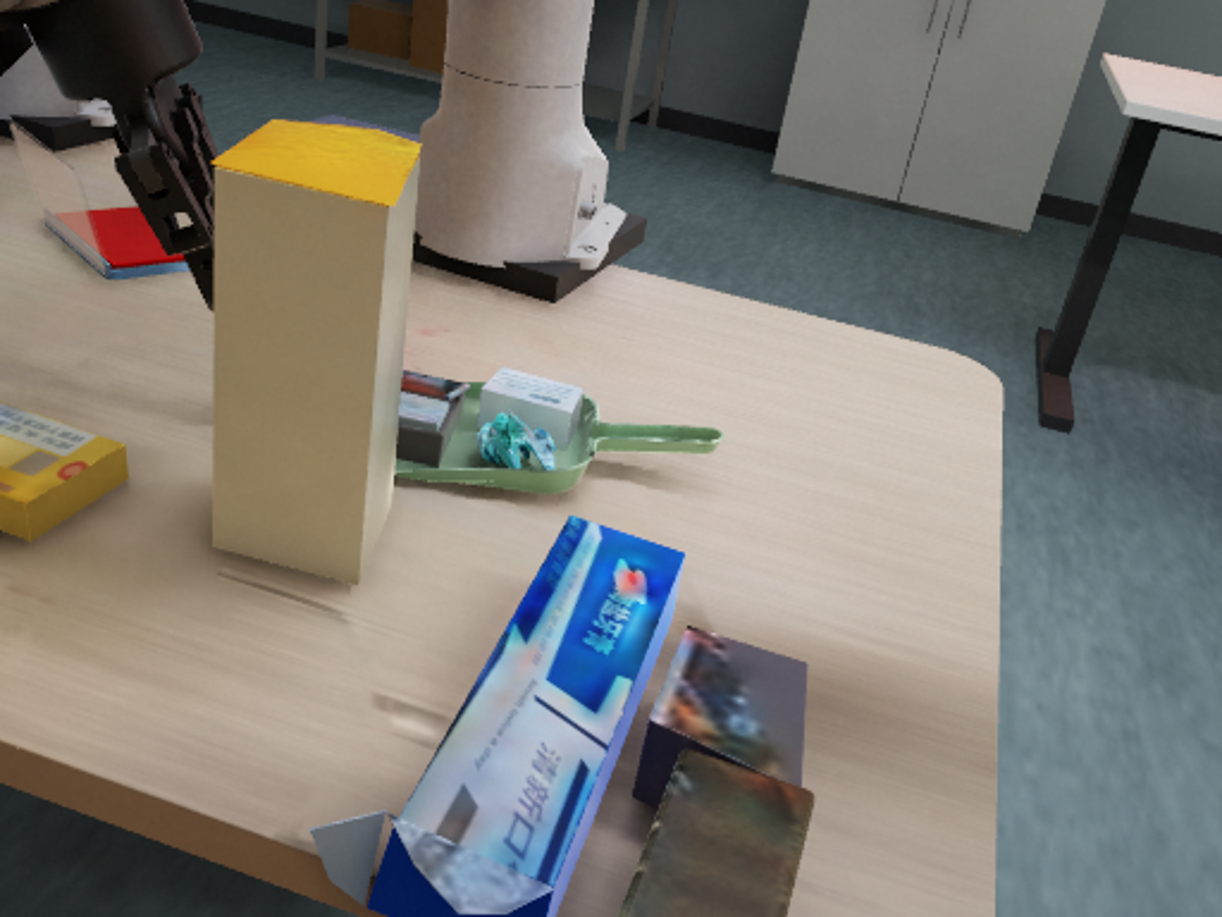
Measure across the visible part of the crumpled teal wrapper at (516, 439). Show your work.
Physical span ≈ 4.5 cm
Edges: (477, 437), (553, 442)
Apparent span = √((553 − 477)² + (442 − 437)²) = 76 px
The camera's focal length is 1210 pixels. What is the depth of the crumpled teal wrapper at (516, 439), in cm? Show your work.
Distance from the camera = focal length × physical span ÷ apparent span = 1210 × 4.5 ÷ 76 = 71.6 cm
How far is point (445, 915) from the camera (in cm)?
42.4
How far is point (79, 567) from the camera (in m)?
0.581
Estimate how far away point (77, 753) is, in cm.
47.8
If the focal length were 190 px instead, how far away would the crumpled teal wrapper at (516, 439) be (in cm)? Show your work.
Distance from the camera = focal length × physical span ÷ apparent span = 190 × 4.5 ÷ 76 = 11.2 cm
